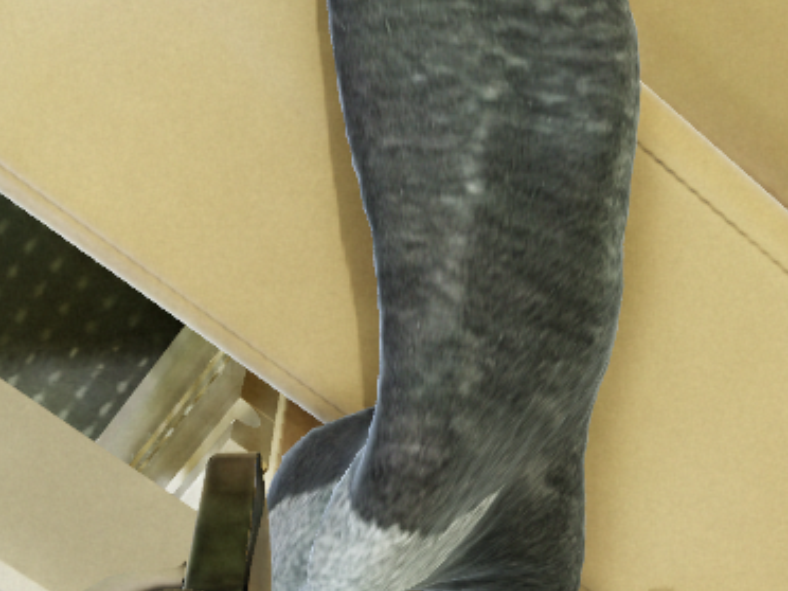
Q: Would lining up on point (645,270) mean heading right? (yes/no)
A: yes
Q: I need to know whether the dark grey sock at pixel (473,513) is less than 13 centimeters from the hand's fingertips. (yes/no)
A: yes
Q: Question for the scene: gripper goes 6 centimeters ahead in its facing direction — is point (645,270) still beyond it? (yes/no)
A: yes
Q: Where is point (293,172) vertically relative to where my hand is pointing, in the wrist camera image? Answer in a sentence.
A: For the arm to point straight at point (293,172), its up/down shift in the gripper's own frame is 2.2 centimeters up.
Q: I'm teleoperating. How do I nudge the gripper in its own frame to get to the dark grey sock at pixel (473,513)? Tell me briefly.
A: You'd move 0.6 centimeters left, 3.5 centimeters down and 5.3 centimeters forward.
